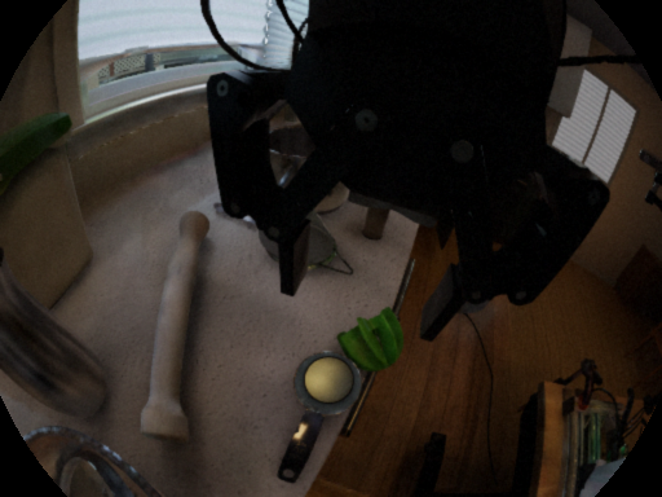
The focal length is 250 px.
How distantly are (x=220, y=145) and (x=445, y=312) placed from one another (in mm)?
112

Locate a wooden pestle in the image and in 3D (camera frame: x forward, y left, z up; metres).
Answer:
(171, 322), at (0.189, 0.146, -0.068)

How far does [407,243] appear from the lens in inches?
14.82

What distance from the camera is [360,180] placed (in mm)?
76

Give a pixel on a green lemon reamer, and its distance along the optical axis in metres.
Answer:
(356, 335), 0.210 metres

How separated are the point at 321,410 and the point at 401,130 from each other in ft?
0.65

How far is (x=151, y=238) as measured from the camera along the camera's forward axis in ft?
1.03

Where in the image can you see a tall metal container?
(83, 381)

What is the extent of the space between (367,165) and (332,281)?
0.788 feet

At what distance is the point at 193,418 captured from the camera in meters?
0.16

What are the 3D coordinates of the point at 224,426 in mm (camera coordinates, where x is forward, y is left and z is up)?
(161, 91, -152)

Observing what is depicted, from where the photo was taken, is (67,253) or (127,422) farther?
(67,253)

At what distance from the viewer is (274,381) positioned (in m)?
0.20

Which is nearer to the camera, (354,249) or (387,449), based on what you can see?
(354,249)

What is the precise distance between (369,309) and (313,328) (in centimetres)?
6.8

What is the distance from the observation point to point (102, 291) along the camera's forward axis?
0.748 ft

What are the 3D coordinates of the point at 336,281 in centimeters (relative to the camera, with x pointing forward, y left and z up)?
(30.3, -0.7, -4.0)

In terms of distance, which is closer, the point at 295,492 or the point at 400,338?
the point at 295,492

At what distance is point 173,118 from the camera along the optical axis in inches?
19.24

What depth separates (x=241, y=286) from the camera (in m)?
0.28
